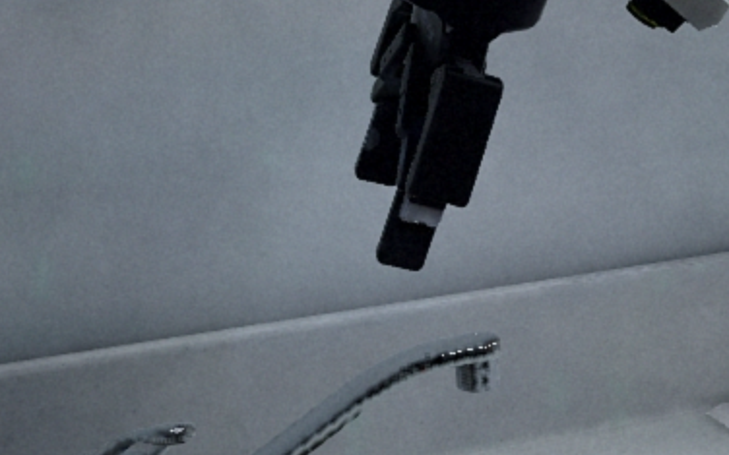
[request] Along the viewing direction, how far away is the spot at pixel (x=615, y=413)?
(1) 88 centimetres (2) 369 centimetres (3) 142 centimetres (4) 229 centimetres
[reply] 3
[request] Say the depth of the spot at pixel (x=146, y=70).
(1) 55 centimetres (2) 121 centimetres (3) 265 centimetres
[reply] 2
[request] the camera and the spot at pixel (x=394, y=273) more than 280 centimetres apart?
(1) No (2) Yes
[reply] 1
[request] What depth would a depth sensor at the camera report for the spot at pixel (x=307, y=275)?
(1) 47 centimetres (2) 129 centimetres (3) 78 centimetres (4) 215 centimetres
[reply] 2
